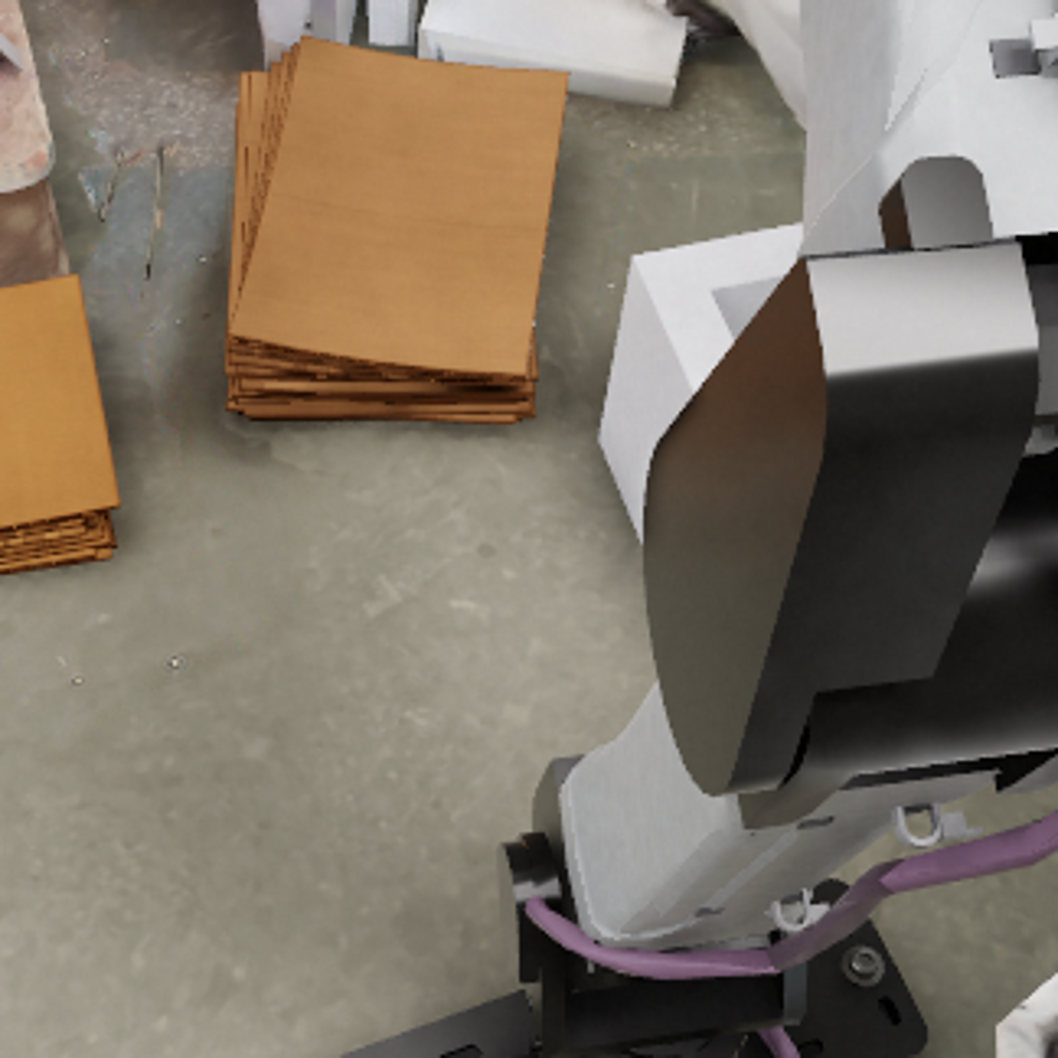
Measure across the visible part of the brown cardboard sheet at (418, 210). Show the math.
Real span ≈ 12.0 cm
Endpoints: (268, 189), (547, 229)
Span in pixels = √((547 − 268)² + (229 − 189)²) = 282 px
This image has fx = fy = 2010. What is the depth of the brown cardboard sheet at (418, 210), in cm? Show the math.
Depth = focal length × real span / span in pixels = 2010 × 12.0 / 282 = 85.5 cm
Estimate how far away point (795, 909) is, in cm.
53.8
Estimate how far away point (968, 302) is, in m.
0.260
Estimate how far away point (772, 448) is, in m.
0.284
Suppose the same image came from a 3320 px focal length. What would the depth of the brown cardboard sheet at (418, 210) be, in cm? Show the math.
Depth = focal length × real span / span in pixels = 3320 × 12.0 / 282 = 141.3 cm
